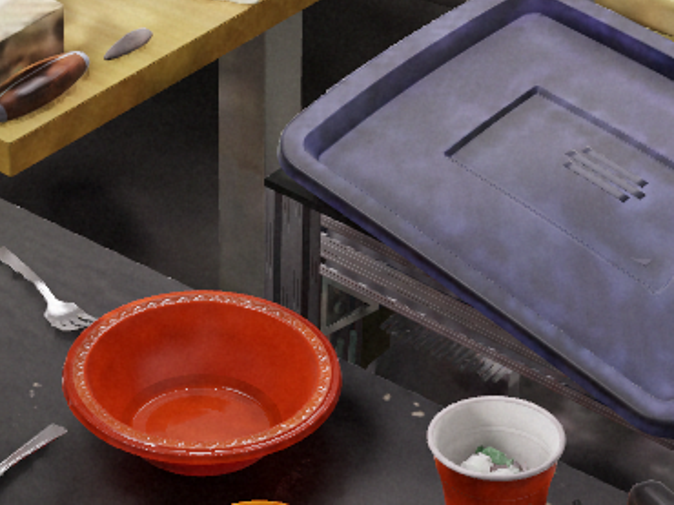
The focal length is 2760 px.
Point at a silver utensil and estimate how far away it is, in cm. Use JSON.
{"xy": [55, 310], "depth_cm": 190.2}
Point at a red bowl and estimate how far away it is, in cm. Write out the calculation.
Location: (153, 403)
Edge pixels: (61, 382), (342, 382)
Apparent size = 342 - 61 = 281 px
True size ≈ 17.7 cm
Depth = focal length · true size / apparent size = 2760 · 17.7 / 281 = 173.9 cm
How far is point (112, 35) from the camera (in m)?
2.176
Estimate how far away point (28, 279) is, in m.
1.926
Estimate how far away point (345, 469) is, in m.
1.752
